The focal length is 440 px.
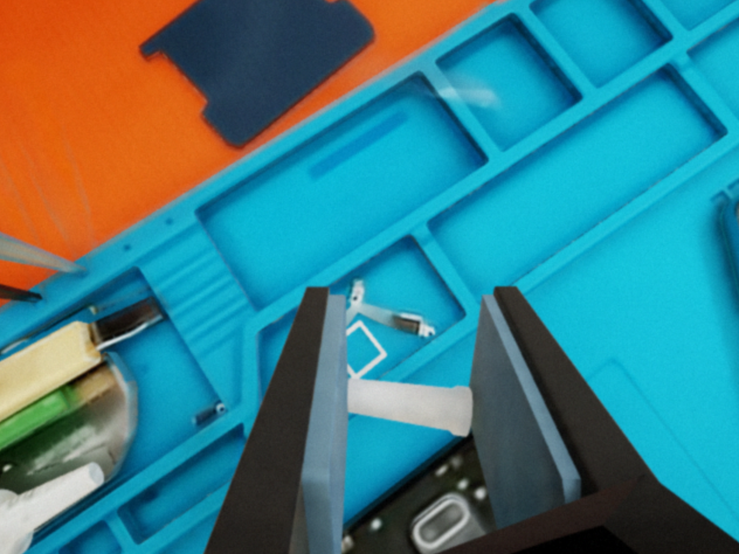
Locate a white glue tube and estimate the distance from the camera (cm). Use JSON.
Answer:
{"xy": [7, 530], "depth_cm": 11.4}

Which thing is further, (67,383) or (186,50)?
(186,50)

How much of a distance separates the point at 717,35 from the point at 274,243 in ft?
0.584

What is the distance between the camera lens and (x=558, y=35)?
16.1cm

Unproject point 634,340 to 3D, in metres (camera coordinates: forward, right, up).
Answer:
(0.145, 0.087, -0.021)

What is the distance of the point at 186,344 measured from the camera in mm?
138

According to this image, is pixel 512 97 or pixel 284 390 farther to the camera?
pixel 512 97

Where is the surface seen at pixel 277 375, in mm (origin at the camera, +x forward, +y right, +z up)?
(60, -12, -13)

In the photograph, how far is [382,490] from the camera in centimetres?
13.7

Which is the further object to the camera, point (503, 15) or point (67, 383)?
point (503, 15)

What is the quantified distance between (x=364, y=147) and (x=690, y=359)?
0.422 ft

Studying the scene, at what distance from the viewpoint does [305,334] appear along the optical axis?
0.068m

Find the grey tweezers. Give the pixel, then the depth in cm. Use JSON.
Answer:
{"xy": [41, 257], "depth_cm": 11.8}

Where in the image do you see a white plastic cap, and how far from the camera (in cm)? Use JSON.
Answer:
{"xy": [412, 397], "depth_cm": 8.8}

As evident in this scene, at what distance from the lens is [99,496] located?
0.134m

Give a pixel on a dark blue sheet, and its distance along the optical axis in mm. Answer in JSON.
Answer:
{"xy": [247, 87], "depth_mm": 155}

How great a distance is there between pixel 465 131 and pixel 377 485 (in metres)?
0.119

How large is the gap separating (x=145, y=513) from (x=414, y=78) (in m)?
0.167

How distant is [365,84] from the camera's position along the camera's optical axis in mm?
152

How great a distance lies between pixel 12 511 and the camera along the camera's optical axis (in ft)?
0.376

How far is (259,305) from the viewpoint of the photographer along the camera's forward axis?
0.144m

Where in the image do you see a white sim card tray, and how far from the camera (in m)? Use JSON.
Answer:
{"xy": [367, 367], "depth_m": 0.141}
